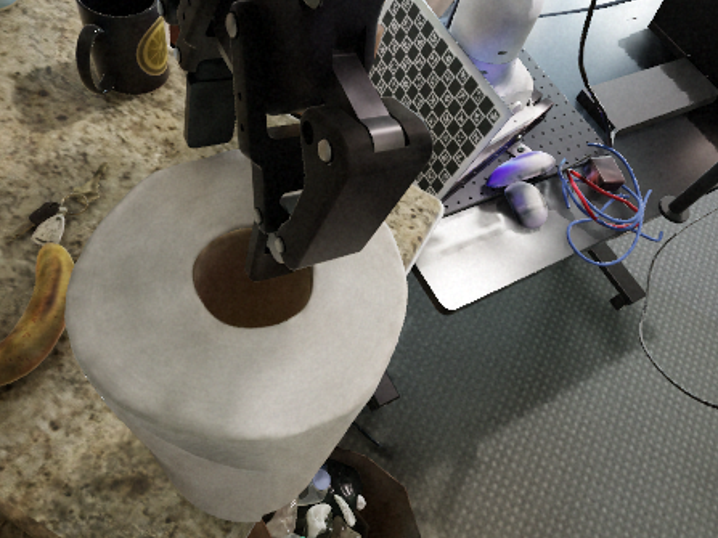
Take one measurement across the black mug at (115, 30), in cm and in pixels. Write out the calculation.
Actual size ≈ 8.7 cm
Edge pixels: (80, 32), (165, 28)
Size in pixels = √((165 − 80)² + (32 − 28)²) = 85 px
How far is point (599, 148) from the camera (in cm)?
103.2
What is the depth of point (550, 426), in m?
1.60
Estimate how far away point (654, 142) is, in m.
1.09
